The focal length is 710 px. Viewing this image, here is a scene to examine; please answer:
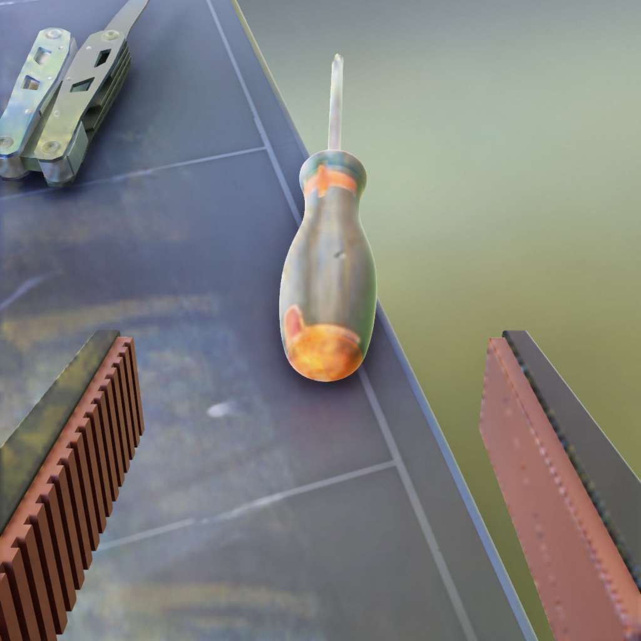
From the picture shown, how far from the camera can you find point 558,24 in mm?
1793

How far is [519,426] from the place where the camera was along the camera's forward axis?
0.116 m

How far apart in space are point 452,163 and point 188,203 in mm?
1210

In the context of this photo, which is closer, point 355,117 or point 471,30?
point 355,117

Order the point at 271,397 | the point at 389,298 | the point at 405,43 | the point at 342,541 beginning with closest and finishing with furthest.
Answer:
1. the point at 342,541
2. the point at 271,397
3. the point at 389,298
4. the point at 405,43

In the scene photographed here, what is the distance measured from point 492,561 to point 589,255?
1.182 m

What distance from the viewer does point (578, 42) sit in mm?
1743

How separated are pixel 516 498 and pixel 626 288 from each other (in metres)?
1.254

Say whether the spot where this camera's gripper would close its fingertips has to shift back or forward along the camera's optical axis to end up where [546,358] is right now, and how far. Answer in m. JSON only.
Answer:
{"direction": "back", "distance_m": 0.020}

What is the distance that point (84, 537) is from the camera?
109 mm

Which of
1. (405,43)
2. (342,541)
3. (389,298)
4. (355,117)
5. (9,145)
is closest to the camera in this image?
(342,541)

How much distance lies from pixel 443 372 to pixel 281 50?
971 mm

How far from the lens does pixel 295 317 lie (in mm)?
253

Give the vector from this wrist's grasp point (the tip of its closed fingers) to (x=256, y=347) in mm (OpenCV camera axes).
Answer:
(-23, 1, 135)

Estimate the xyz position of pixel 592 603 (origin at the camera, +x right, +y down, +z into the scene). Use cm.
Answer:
(3.3, 3.4, 8.5)

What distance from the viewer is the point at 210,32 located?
0.422 m

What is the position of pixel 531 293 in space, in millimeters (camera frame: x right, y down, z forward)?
(372, -48, 1255)

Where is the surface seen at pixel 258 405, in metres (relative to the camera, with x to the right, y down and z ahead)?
(-0.023, 0.032, 0.267)

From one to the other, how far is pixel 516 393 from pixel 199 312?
0.637 ft

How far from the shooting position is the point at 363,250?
27.4 cm

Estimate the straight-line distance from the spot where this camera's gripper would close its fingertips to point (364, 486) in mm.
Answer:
111

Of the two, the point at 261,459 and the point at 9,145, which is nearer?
the point at 261,459

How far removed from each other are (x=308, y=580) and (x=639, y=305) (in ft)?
3.808

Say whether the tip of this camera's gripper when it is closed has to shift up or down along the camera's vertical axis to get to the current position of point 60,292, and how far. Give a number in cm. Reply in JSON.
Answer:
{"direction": "up", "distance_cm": 2.2}

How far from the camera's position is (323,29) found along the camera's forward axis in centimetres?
177.4

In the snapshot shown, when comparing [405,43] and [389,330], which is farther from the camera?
[405,43]

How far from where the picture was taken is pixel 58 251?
314 mm
